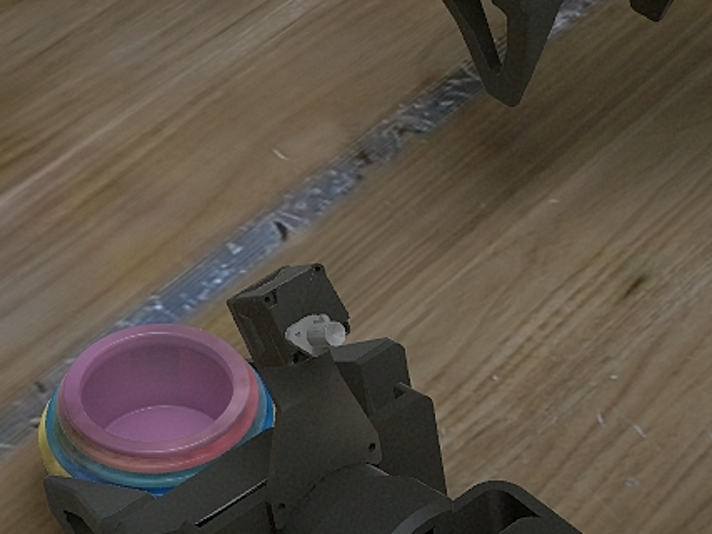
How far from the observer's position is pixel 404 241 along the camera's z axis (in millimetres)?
1070

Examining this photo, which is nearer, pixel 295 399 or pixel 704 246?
pixel 295 399

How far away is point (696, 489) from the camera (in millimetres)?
963

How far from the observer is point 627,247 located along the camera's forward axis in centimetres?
106.6

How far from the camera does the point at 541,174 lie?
1.102 meters

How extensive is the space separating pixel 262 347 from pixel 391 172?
0.298m

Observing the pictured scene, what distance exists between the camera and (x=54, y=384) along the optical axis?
1.007 meters

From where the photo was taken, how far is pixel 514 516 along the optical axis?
836 millimetres

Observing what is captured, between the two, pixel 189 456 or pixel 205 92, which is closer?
pixel 189 456

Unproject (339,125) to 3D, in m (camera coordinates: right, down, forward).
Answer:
(-0.007, -0.061, 1.128)

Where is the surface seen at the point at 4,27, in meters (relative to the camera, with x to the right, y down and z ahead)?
(-0.160, -0.109, 1.184)

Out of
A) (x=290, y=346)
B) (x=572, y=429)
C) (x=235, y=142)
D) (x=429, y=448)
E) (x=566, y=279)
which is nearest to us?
(x=290, y=346)

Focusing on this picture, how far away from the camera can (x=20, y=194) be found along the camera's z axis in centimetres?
109.4

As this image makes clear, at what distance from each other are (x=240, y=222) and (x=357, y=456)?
0.243m

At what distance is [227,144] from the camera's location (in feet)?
3.671

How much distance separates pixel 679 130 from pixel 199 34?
222 millimetres

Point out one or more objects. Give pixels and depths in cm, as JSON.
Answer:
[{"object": "purple toy cup", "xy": [114, 392], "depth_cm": 93.2}]

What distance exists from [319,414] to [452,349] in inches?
7.53
